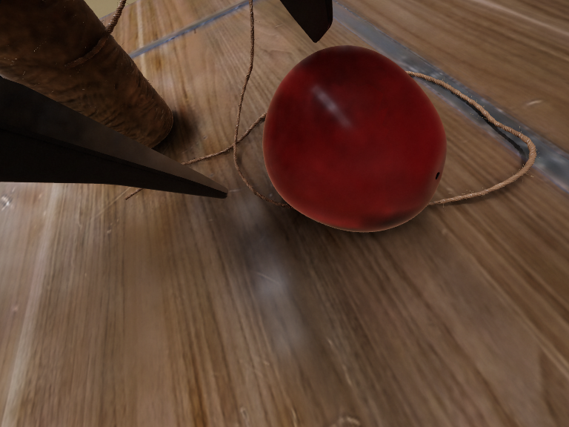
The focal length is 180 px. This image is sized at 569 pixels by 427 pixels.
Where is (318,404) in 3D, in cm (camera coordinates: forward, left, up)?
(8.3, -1.6, -8.9)

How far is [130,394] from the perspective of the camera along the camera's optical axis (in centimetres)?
9.8

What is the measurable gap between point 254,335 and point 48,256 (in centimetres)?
18.7

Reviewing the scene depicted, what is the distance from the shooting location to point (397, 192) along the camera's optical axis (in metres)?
0.062

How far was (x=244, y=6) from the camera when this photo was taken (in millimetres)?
253

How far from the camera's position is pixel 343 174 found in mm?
64

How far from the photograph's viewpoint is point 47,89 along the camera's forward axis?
11.0cm

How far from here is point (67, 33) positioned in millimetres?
100

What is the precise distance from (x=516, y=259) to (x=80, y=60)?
0.267 m

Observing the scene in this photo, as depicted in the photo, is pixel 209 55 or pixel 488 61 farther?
pixel 209 55

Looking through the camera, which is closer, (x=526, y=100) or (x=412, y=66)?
(x=526, y=100)

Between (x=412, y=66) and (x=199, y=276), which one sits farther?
(x=412, y=66)

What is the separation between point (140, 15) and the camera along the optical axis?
316 millimetres

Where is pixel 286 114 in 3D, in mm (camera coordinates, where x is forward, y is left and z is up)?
(69, -1, 38)

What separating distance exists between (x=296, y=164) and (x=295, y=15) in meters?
0.059

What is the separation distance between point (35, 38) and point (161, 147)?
0.084 metres

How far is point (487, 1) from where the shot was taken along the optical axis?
165 millimetres
